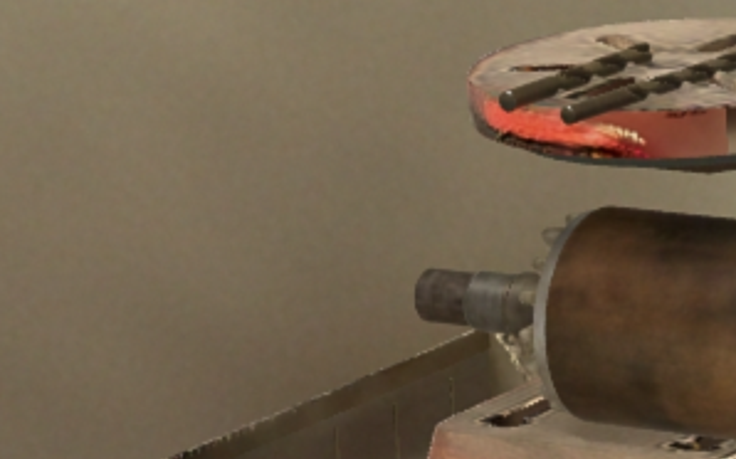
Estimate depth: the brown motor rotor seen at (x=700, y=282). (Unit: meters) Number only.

3.05

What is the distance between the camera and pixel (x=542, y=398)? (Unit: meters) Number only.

3.20

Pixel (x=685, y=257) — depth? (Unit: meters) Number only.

3.06

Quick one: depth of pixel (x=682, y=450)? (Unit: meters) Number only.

3.10

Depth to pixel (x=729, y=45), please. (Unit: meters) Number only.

3.16

